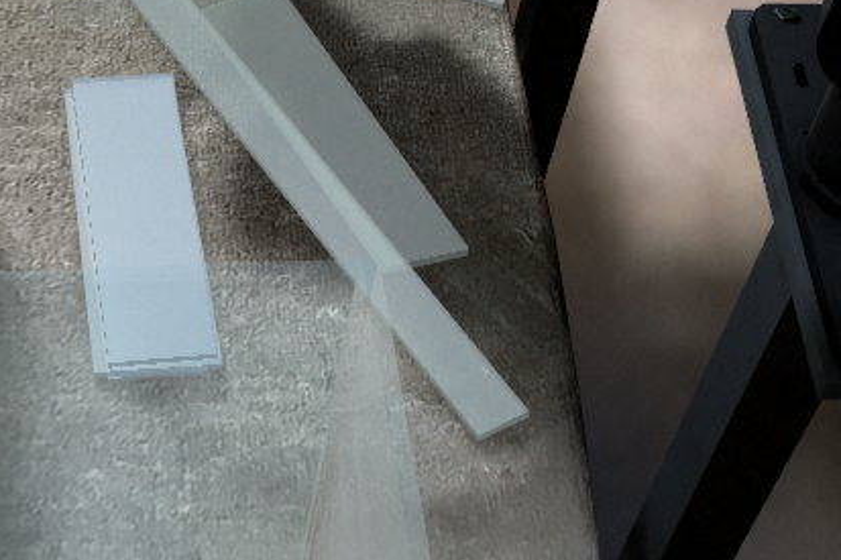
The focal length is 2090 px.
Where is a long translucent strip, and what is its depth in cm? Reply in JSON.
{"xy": [337, 229], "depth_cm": 86.6}
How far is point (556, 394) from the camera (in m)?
0.840
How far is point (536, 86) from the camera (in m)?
1.524
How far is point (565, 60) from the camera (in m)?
1.503
